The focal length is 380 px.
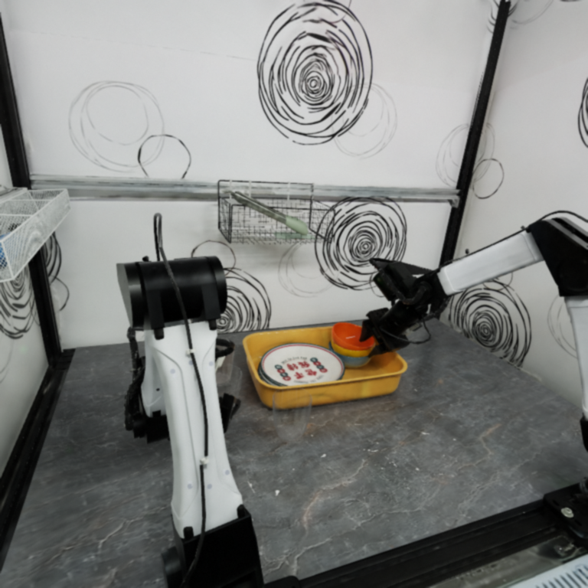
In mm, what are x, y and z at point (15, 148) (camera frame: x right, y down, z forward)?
(-586, -307, 810)

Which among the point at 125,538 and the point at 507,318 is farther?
the point at 507,318

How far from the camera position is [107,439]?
701 mm

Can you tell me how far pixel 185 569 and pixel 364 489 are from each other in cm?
36.1

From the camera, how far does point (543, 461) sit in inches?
28.29

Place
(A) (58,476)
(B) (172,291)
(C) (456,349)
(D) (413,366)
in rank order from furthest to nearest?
(C) (456,349), (D) (413,366), (A) (58,476), (B) (172,291)

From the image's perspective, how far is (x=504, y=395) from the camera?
0.91 meters

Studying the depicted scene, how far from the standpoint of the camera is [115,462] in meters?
0.65

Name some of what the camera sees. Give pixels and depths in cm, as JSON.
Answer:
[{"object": "long utensil", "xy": [280, 217], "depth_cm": 88.5}, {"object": "clear glass cup", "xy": [292, 419], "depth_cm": 68.8}, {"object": "white wire basket", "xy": [56, 217], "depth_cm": 73.5}]

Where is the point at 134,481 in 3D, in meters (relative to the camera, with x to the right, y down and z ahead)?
(-0.257, 0.301, 0.619)

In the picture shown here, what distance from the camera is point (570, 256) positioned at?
54.8 centimetres

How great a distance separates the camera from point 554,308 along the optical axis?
993 millimetres

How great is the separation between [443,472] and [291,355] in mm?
426

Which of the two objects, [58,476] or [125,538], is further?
[58,476]

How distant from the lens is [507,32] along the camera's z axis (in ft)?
3.53

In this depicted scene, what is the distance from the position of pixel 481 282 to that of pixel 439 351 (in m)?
0.47

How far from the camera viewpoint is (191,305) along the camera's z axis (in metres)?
0.37

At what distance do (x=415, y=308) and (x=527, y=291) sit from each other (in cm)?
50.5
